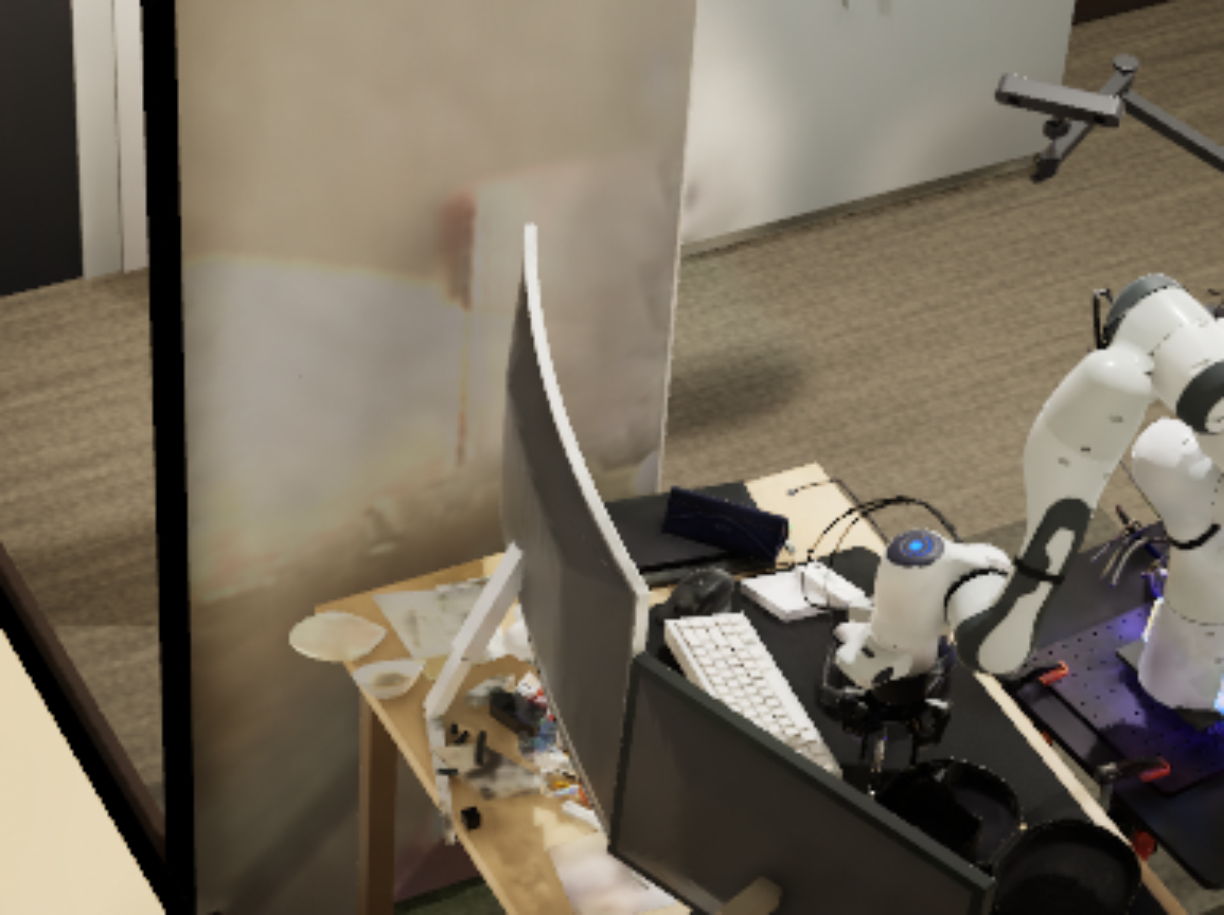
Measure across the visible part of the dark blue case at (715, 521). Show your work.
Actual size ~ 16.6 cm
Opposite edges: (667, 508), (784, 541)
Apparent size = sqrt((784 - 667)**2 + (541 - 508)**2) = 122 px
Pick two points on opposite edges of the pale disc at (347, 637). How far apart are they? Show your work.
Actual size ~ 12.3 cm
Opposite edges: (289, 637), (383, 637)
Apparent size = 383 - 289 = 94 px
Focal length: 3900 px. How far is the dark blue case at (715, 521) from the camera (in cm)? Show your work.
Depth = focal length * actual size / apparent size = 3900 * 16.6 / 122 = 530.7 cm
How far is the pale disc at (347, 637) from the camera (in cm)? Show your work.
Depth = focal length * actual size / apparent size = 3900 * 12.3 / 94 = 510.3 cm
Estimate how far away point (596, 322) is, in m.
5.22
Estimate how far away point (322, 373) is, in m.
5.04
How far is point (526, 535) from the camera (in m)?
4.79
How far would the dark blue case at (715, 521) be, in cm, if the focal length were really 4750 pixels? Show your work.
Depth = focal length * actual size / apparent size = 4750 * 16.6 / 122 = 646.3 cm
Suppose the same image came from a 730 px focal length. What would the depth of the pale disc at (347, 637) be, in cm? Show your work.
Depth = focal length * actual size / apparent size = 730 * 12.3 / 94 = 95.5 cm
